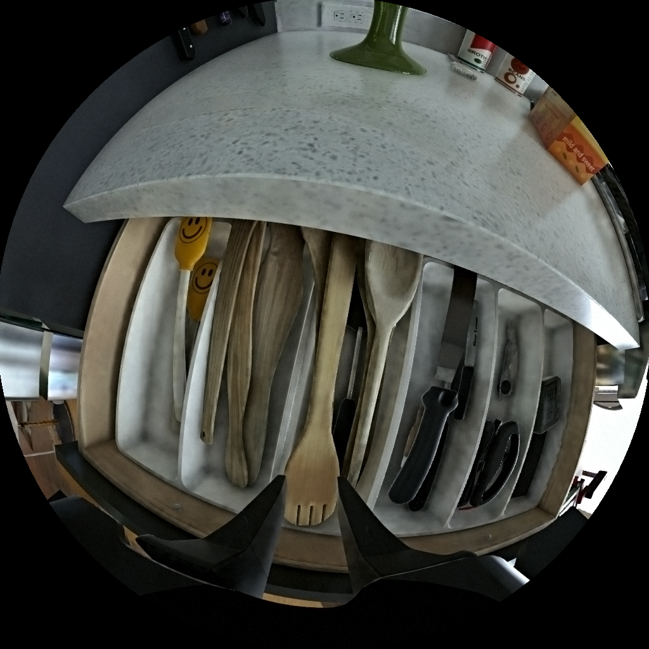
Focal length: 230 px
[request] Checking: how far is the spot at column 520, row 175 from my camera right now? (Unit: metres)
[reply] 0.090 m.
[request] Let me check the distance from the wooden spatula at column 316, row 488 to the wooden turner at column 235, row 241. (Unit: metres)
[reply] 0.233 m.
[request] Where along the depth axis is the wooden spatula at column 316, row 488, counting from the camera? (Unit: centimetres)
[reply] 16.1 cm.
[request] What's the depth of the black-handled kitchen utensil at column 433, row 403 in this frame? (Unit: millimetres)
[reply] 177 mm.
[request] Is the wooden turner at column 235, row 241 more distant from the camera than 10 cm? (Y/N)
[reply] Y.
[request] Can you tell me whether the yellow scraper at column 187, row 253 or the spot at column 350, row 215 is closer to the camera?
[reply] The spot at column 350, row 215.
